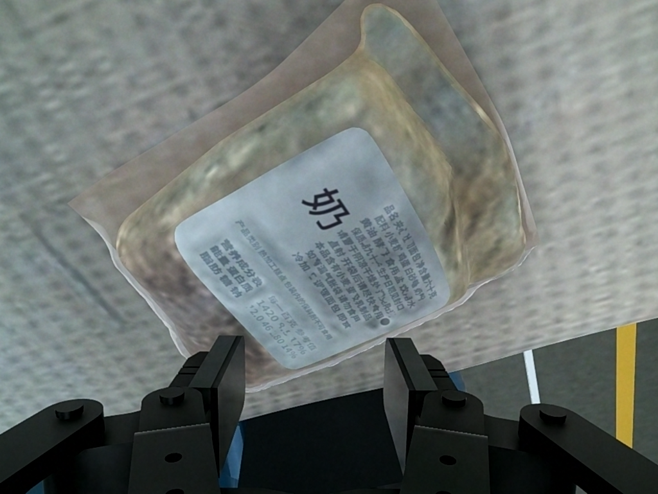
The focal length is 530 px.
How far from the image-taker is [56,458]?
9.1cm

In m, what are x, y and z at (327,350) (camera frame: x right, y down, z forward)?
(-0.001, 0.036, 0.185)

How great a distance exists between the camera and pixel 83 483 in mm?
100

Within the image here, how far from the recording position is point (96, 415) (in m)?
0.10

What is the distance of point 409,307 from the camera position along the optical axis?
174 millimetres

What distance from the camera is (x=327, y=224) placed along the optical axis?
153 mm

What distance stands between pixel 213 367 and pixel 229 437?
19 millimetres

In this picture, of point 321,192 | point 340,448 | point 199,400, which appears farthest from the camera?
point 340,448

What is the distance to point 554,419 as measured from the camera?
0.10 m

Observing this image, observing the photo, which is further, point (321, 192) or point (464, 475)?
point (321, 192)

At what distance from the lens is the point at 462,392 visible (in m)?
0.11

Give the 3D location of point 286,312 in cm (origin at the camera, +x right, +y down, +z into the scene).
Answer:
(-1.4, 2.2, 17.3)

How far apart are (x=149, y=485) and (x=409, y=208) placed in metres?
0.10

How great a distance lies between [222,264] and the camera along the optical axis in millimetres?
160

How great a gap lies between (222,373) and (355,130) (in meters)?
0.07

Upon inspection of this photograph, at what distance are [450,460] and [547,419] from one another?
3.1 centimetres

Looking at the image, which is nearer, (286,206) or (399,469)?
(286,206)
